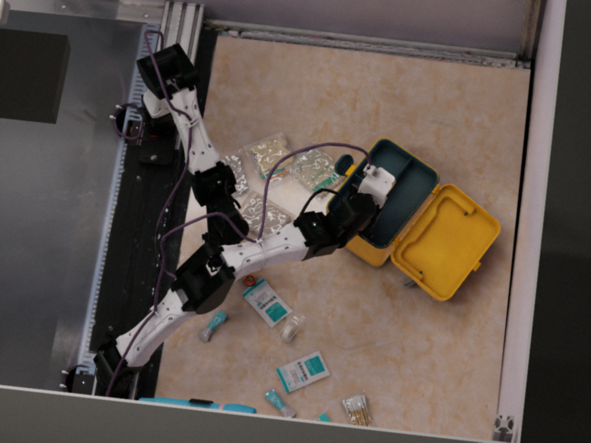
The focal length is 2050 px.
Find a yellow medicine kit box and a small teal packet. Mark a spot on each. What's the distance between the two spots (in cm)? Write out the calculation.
Yellow medicine kit box: at (429, 251), depth ~ 426.7 cm
Small teal packet: at (272, 394), depth ~ 421.4 cm
Offset in the image plane ~ 44.0 cm
Depth offset = 426.7 - 421.4 = 5.3 cm
Straight-line distance = sqrt(offset in the image plane**2 + depth offset**2) = sqrt(44.0**2 + 5.3**2) = 44.3 cm
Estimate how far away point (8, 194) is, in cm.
441.8
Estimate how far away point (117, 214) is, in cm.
439.4
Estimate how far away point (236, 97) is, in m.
4.514
